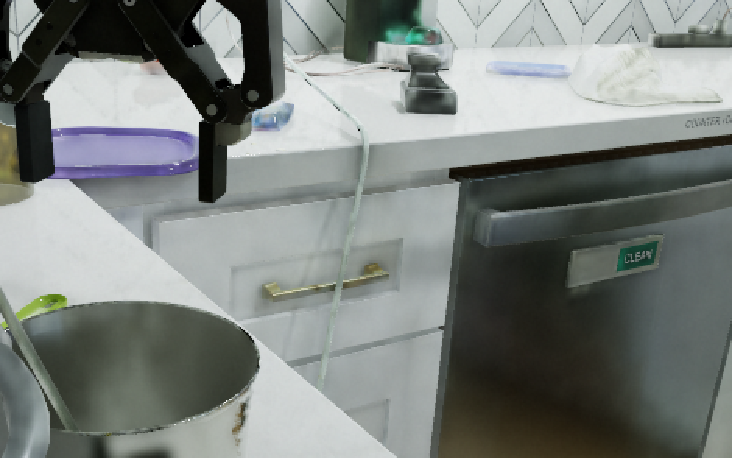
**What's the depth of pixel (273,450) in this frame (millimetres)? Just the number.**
339

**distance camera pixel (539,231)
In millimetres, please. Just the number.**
1068

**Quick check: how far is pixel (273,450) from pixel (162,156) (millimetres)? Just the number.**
489

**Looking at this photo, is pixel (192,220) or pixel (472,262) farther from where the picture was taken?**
pixel (472,262)

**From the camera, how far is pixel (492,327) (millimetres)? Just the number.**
1129

